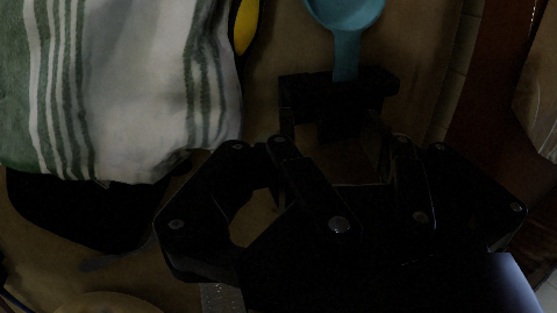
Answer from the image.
How far does the arm still need to advance before the fingertips are even with the spot at pixel 80,83? No need to be exact.
About 1 centimeter.
How far does the arm still need to advance before the fingertips are even with the spot at pixel 364,89? No need to be exact.
About 5 centimeters.
How far does the arm still need to advance before the fingertips are even with the spot at pixel 238,230? No need to be exact.
About 7 centimeters.
The spot at pixel 238,230 relative to the end effector axis, up/down, as seen from the wrist camera? No need to be exact.
17 centimeters down.
What's the left-right separation from the fingertips to the spot at pixel 364,89? No need to be exact.
4 centimeters to the right.
Estimate the left/right move needed to align the gripper with the spot at pixel 238,230. No need to be exact.
8 centimeters to the left.
Relative to the claw's center line in the wrist camera, how far up or down is the spot at pixel 80,83? No need to be exact.
3 centimeters up.
